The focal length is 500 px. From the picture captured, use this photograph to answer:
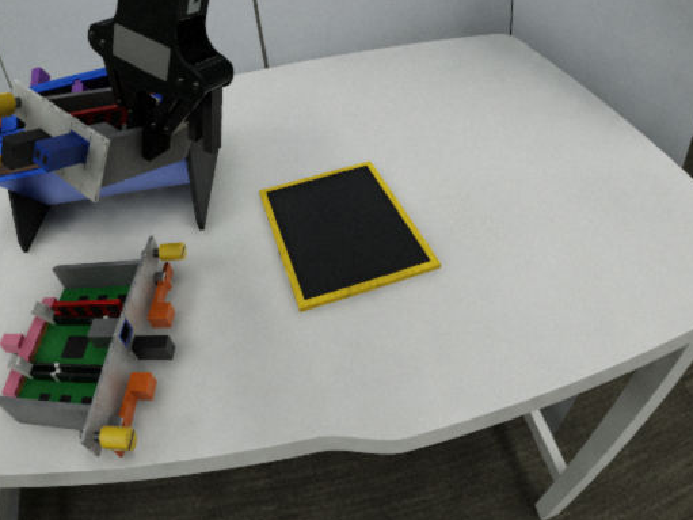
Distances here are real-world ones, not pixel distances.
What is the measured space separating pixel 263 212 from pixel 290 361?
0.549 ft

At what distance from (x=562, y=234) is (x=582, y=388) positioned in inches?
5.56

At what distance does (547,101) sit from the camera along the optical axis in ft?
1.855

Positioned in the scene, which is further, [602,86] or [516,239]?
[602,86]

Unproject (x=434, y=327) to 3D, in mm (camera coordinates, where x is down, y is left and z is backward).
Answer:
(49, -63, -351)

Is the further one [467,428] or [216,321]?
[216,321]

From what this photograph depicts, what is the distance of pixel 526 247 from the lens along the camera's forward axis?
0.397 meters

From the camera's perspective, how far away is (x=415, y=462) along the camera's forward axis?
1005 millimetres

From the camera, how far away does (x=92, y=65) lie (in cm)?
63.2

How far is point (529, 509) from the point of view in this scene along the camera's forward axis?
898mm

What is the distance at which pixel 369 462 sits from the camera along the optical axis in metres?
1.014

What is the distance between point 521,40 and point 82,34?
685mm

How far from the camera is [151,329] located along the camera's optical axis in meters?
0.367

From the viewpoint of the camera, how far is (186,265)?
1.360 feet

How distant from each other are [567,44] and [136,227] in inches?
24.14

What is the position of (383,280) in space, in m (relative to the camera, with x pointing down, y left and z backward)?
(0.016, -0.028, -0.379)

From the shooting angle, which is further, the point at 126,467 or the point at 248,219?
the point at 248,219

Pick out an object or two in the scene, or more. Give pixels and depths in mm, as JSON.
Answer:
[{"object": "mat", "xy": [347, 239], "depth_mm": 414}, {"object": "blue box", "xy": [29, 201], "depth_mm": 448}, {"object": "transceiver", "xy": [46, 156], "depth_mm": 214}, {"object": "card", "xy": [87, 364], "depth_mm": 322}]
